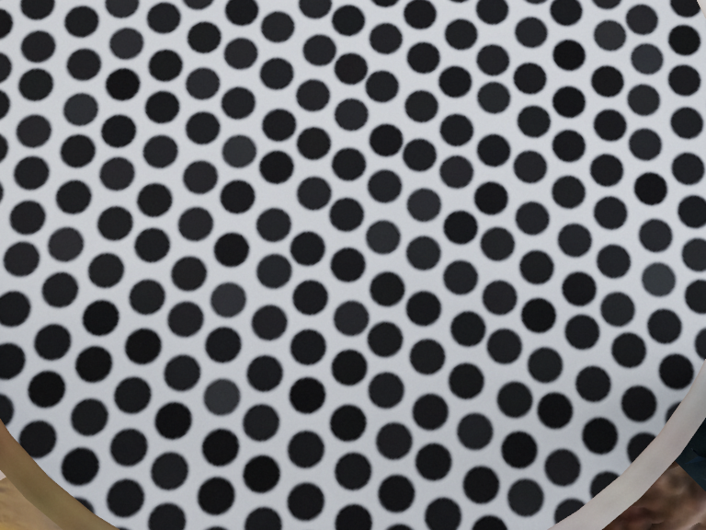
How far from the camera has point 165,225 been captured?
0.067 meters

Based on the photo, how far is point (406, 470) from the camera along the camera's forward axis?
6.4 cm

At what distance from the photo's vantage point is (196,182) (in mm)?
67

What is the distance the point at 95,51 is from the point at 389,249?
0.040 m

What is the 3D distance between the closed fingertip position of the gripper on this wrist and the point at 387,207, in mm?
35

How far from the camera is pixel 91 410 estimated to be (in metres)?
0.064

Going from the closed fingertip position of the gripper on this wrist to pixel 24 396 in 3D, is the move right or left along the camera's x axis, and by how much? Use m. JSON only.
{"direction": "left", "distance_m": 0.031}

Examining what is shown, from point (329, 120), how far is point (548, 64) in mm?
26

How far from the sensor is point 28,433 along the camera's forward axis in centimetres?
6.3

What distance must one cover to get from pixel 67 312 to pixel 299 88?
0.035m

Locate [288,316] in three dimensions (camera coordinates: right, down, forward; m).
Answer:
(-0.007, 0.006, 0.066)

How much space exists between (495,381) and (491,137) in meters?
0.027

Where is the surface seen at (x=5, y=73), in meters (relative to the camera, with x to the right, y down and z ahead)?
(-0.039, -0.022, 0.068)

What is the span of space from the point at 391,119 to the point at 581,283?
0.093 ft

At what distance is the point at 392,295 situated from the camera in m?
0.066

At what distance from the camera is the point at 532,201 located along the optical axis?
0.224 feet

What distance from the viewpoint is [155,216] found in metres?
0.067

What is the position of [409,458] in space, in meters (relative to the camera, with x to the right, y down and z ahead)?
(0.006, 0.021, 0.064)

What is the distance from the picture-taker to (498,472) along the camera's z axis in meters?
0.064

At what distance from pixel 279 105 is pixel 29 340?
3.7cm

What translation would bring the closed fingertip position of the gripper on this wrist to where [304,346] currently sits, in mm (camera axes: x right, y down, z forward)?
(-1, -2, -31)
